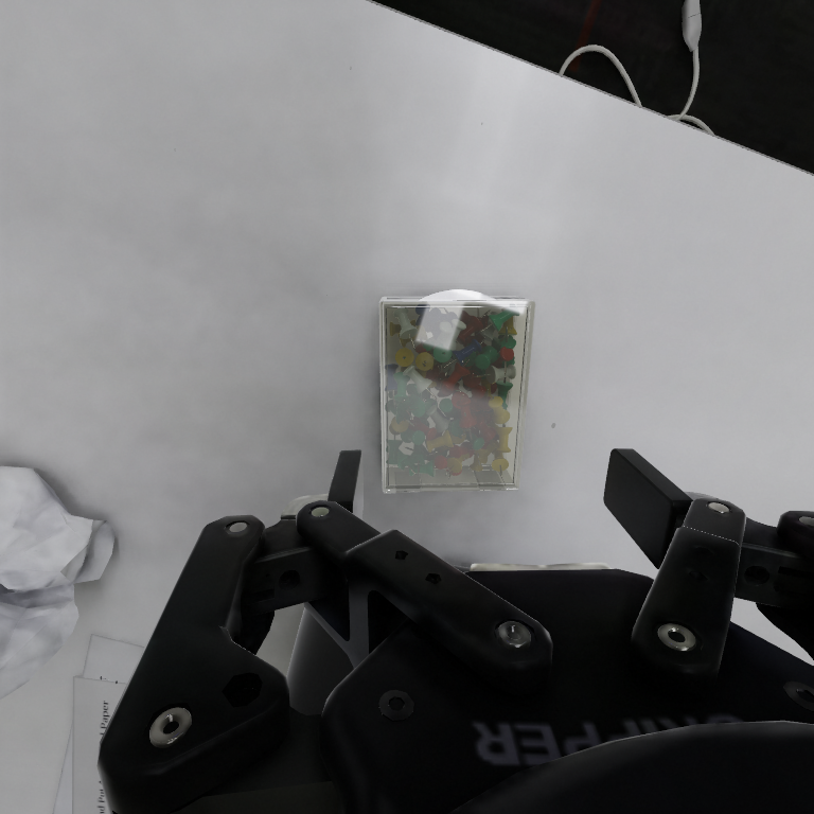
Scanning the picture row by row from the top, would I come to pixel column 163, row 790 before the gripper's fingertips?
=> No.
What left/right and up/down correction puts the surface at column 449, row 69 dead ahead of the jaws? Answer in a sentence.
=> The alignment correction needed for the surface at column 449, row 69 in the tool frame is 0.7 centimetres left and 14.4 centimetres up.
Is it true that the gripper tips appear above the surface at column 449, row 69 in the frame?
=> No.
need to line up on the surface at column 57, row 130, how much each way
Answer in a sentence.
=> To face the surface at column 57, row 130 head-on, the hand should translate 17.0 centimetres left and 12.0 centimetres up.
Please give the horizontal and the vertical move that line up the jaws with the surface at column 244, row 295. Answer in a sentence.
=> To aim the arm at the surface at column 244, row 295, jog it 10.1 centimetres left and 5.3 centimetres up.
